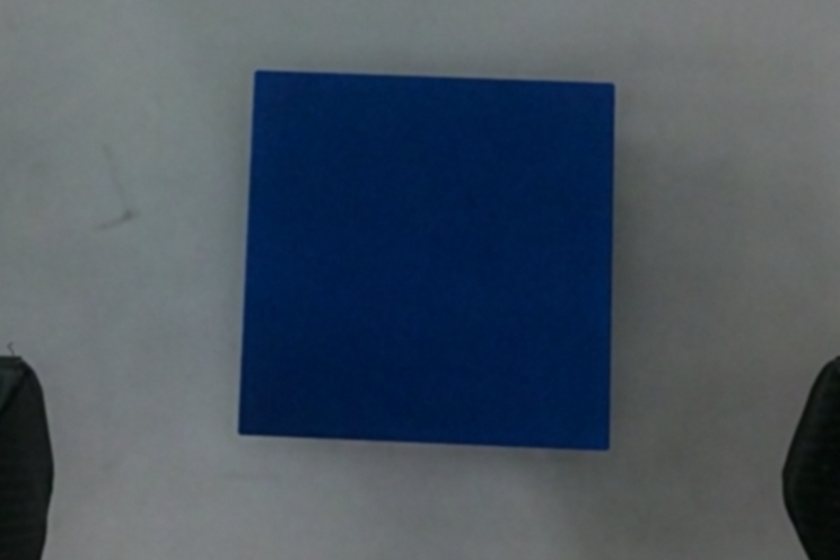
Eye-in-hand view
The off-center distance of pixel (113, 364) from the gripper centerline is 0.05 m to the left.
To grasp pixel (290, 185), the jaws have to slide left.
Distance from the claw tips to the blue cube at (414, 216) is estimated at 0.03 m.
Looking down the gripper's axis, the fingertips are behind pixel (418, 152) by 0.03 m.
